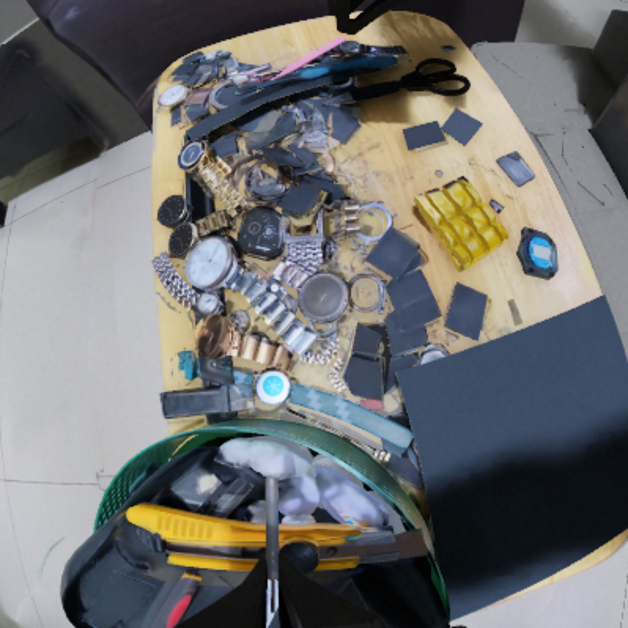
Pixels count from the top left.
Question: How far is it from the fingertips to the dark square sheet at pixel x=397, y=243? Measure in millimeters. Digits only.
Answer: 260

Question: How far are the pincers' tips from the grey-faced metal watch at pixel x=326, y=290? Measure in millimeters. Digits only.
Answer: 211

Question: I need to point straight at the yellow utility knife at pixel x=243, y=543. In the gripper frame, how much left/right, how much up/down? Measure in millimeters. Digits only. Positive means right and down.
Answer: -17, 35

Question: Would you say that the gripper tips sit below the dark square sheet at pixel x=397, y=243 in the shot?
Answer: yes

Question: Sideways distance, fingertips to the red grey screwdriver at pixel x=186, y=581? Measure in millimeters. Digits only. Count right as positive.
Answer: -59

